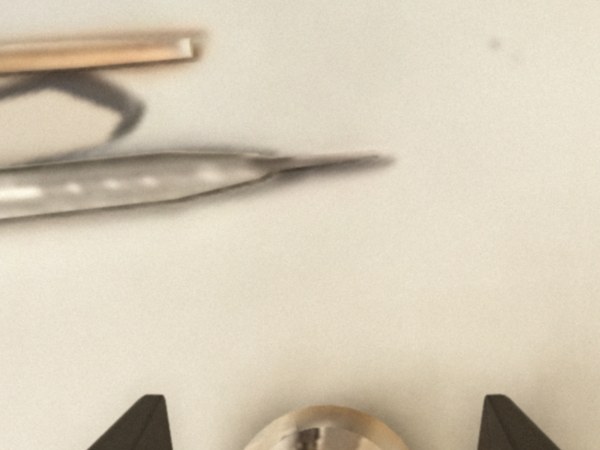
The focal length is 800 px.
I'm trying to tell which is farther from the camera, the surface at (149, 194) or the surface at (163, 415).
The surface at (149, 194)
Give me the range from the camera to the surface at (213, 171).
Roughly 6.1 inches
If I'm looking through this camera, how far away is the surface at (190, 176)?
Roughly 6.1 inches
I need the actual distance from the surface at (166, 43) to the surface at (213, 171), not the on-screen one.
Roughly 1.2 inches
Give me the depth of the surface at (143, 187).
Roughly 6.1 inches
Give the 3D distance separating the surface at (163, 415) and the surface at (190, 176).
Roughly 2.2 inches
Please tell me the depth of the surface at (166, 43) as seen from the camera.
Roughly 6.5 inches
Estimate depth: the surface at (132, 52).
Roughly 6.5 inches
